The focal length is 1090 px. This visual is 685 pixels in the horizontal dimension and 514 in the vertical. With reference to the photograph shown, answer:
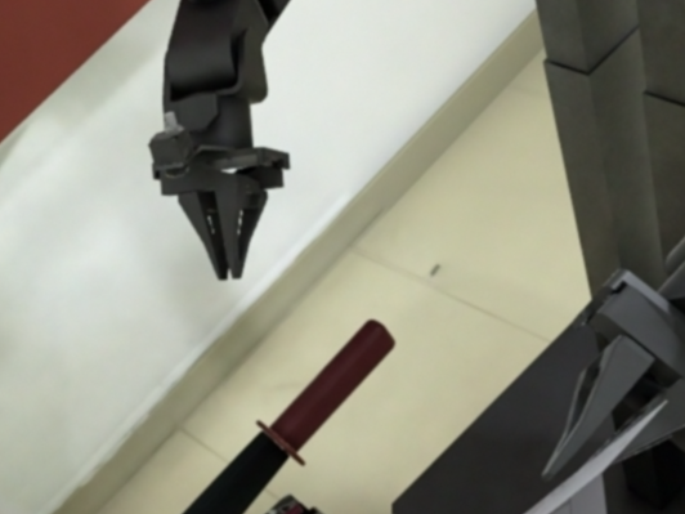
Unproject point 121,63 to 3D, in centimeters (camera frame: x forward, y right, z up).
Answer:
(168.0, -33.9, 29.4)

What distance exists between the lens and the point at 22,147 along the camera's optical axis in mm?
1596

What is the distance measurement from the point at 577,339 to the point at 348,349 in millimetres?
758

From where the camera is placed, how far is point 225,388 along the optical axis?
2080mm

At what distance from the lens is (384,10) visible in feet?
6.79

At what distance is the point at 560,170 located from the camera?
2198mm

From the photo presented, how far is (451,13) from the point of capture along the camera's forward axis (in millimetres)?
2209

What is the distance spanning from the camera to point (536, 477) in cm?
148.0

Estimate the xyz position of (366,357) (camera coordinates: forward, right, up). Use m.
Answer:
(0.929, 0.019, -0.085)

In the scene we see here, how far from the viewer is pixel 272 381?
205.7 cm

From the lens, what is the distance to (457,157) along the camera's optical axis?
7.576 feet

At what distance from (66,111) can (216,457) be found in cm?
70.5

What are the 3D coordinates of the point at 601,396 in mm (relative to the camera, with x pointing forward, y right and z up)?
(571, 129, -71)

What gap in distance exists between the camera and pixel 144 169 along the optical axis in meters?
1.78
